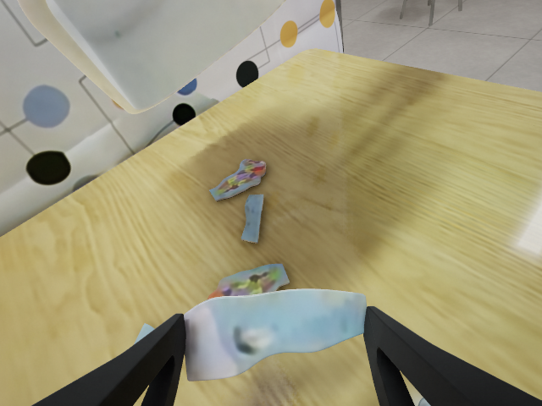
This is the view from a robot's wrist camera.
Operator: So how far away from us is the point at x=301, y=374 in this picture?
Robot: That's 19.1 centimeters.
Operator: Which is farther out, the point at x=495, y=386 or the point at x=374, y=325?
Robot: The point at x=374, y=325 is further.
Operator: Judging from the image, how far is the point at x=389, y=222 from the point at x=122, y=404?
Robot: My estimate is 22.2 centimeters.
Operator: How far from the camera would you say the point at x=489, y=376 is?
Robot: Roughly 6.9 centimeters.
